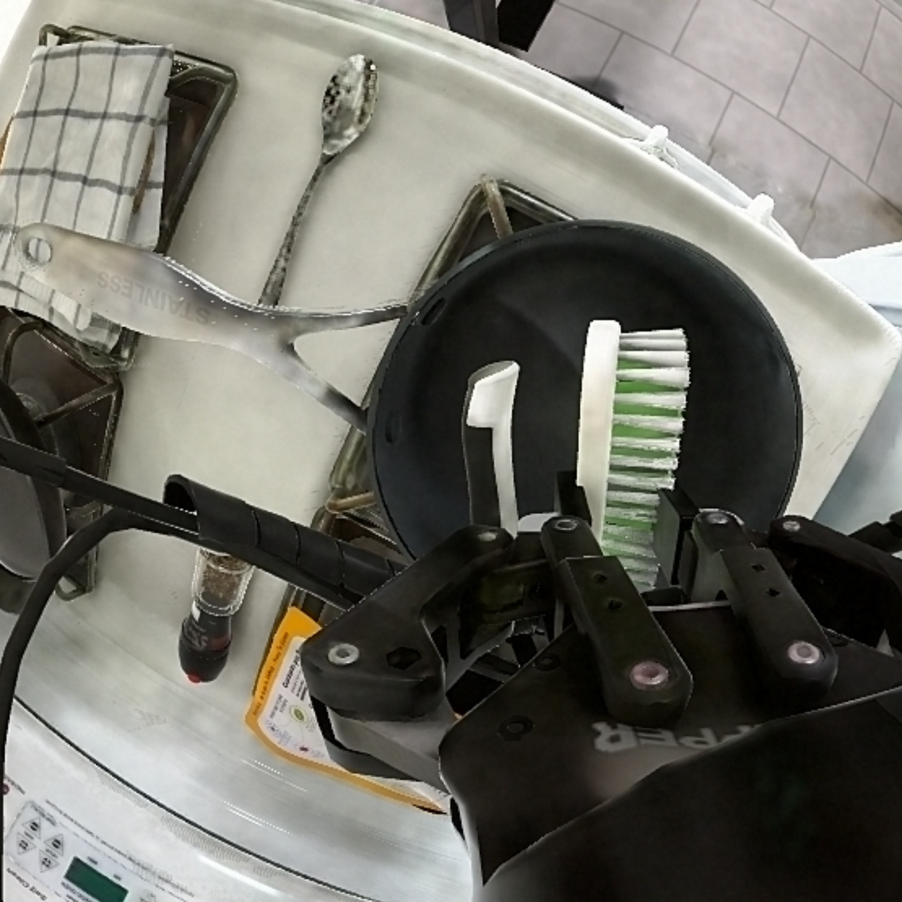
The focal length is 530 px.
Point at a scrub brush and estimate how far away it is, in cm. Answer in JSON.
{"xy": [613, 454], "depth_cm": 15.4}
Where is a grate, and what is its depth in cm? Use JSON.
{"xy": [498, 202], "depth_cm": 24.9}
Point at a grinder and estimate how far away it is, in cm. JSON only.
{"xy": [215, 636], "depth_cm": 30.4}
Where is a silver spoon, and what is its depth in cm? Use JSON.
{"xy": [346, 98], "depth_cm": 26.2}
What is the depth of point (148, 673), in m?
0.352
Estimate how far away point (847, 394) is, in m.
0.297
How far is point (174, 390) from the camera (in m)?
0.303
